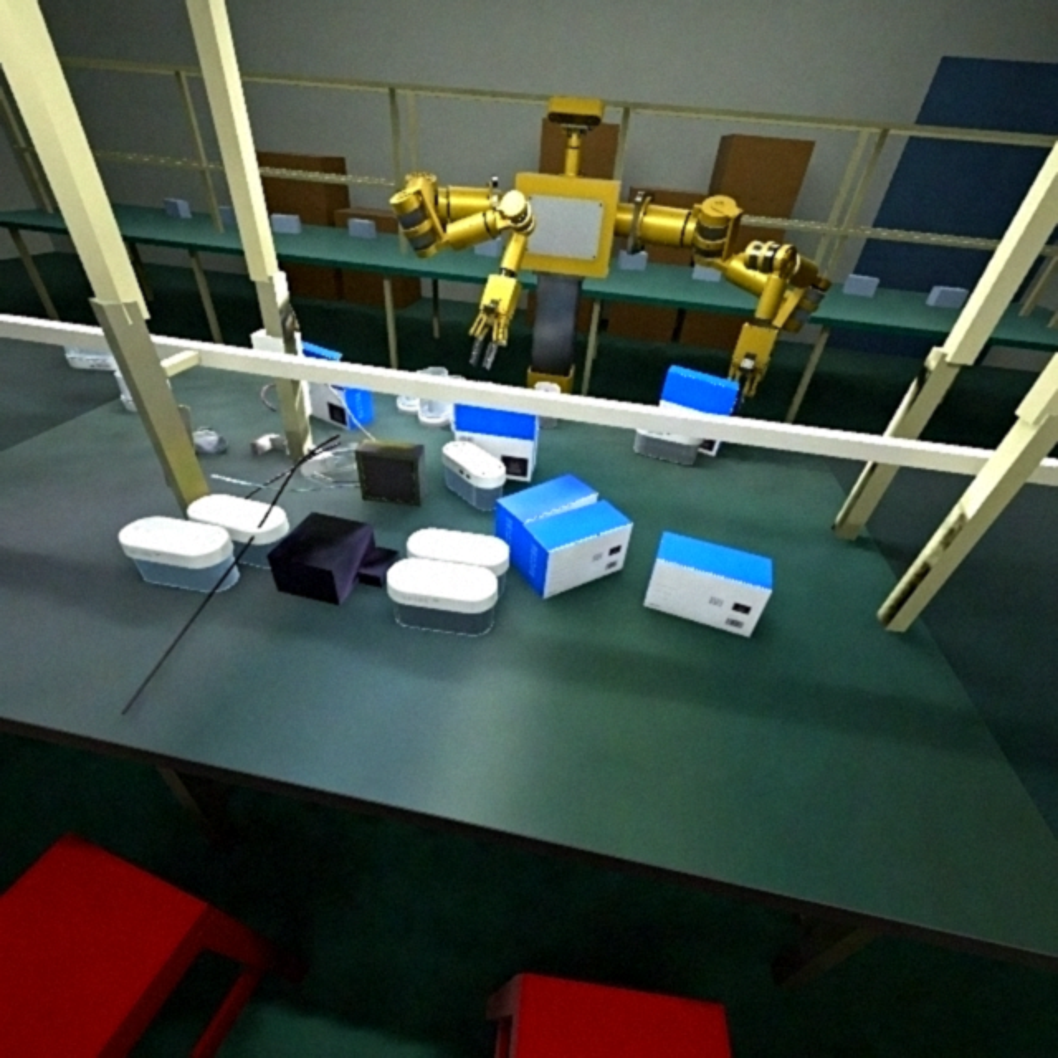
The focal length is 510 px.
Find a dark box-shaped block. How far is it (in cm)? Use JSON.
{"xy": [319, 574], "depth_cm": 83.4}
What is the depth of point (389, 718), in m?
0.708
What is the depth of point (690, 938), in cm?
114.8
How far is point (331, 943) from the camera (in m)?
1.095
